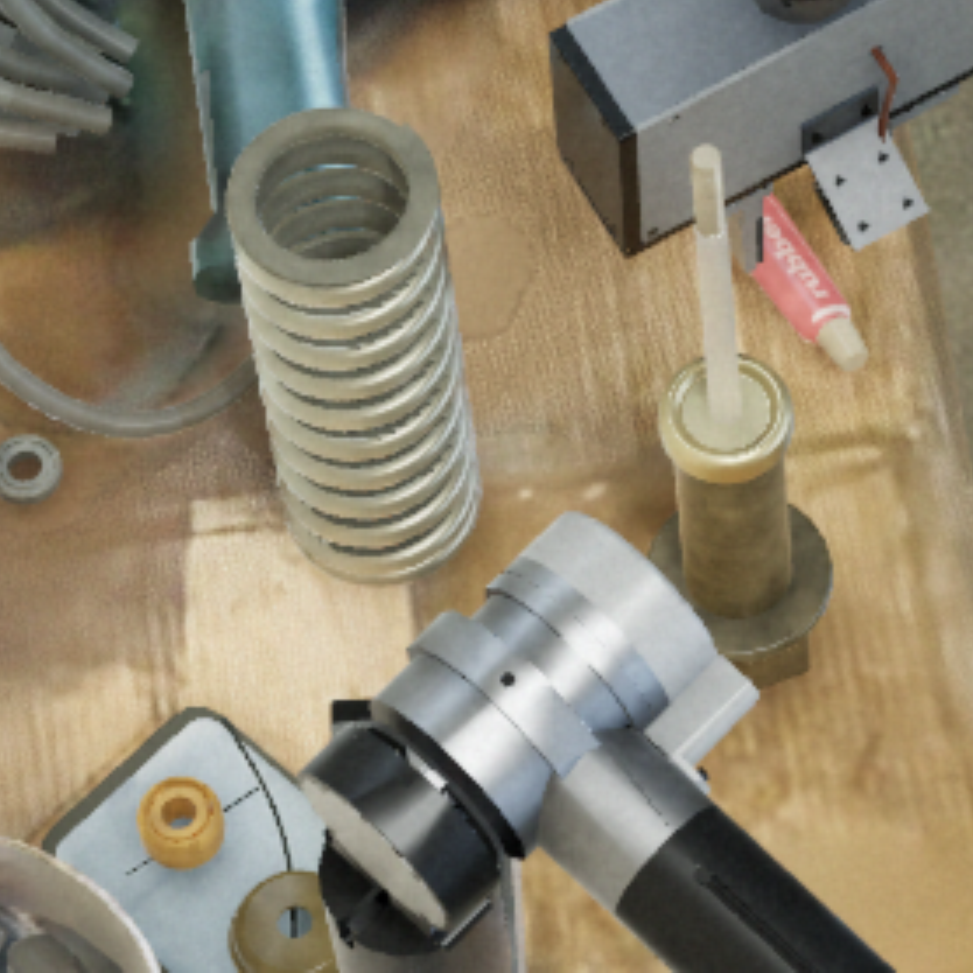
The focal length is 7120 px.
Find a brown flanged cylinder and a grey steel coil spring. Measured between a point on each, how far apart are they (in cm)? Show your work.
Brown flanged cylinder: at (736, 491), depth ~ 216.3 cm
Grey steel coil spring: at (365, 351), depth ~ 217.5 cm
Gap across the image ~ 12.1 cm
Depth gap = 217.5 - 216.3 = 1.2 cm
Total distance = sqrt(gap across the image**2 + depth gap**2) = sqrt(12.1**2 + 1.2**2) = 12.2 cm
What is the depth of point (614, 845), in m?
1.62
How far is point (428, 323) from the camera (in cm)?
218.1
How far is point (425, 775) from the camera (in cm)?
162.1
